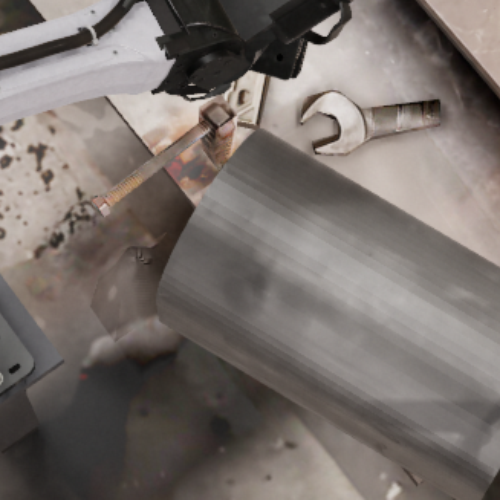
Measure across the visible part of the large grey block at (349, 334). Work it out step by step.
Real size ≈ 18.6 cm
Opposite edges: (306, 409), (418, 218)
Size in pixels = √((418 − 306)² + (409 − 218)²) = 221 px
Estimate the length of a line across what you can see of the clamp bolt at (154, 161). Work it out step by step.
Real size ≈ 11.8 cm
Opposite edges: (96, 209), (206, 119)
Size in pixels = √((206 − 96)² + (209 − 119)²) = 142 px
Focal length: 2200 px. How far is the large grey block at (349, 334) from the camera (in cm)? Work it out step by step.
Depth = focal length × real size ÷ size in pixels = 2200 × 18.6 ÷ 221 = 185.2 cm
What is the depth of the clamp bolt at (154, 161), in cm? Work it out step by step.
Depth = focal length × real size ÷ size in pixels = 2200 × 11.8 ÷ 142 = 182.8 cm
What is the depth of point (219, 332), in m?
1.760
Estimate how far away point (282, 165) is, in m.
1.747
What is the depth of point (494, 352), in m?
1.698
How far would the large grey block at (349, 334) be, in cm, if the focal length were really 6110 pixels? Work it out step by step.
Depth = focal length × real size ÷ size in pixels = 6110 × 18.6 ÷ 221 = 514.2 cm
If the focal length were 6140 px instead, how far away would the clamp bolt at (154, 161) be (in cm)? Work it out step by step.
Depth = focal length × real size ÷ size in pixels = 6140 × 11.8 ÷ 142 = 510.2 cm
